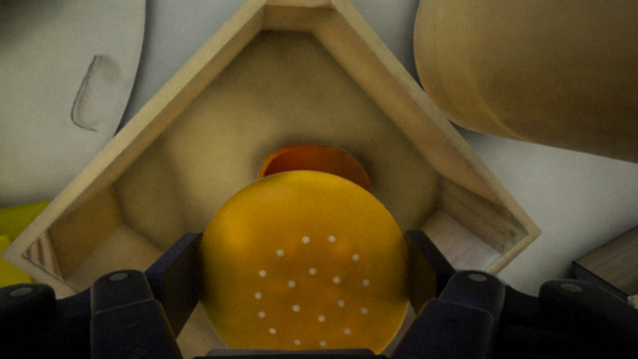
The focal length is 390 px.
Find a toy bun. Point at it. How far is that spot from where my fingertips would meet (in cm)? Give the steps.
Where the fingertips would meet: pixel (305, 254), depth ≈ 14.4 cm
Toy bun: pixel (277, 287), depth ≈ 11.6 cm
Forward = object depth - fingertip depth = 11.6 - 14.4 = -2.8 cm
Right of the fingertips ≈ -0.7 cm
Down from the fingertips ≈ 0.5 cm
Distance = √(forward² + right² + down²) = √((-2.8)² + (-0.7)² + 0.5²) = 2.9 cm
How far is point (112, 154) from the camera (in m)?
0.117
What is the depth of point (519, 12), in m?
0.107
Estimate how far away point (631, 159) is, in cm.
10.5
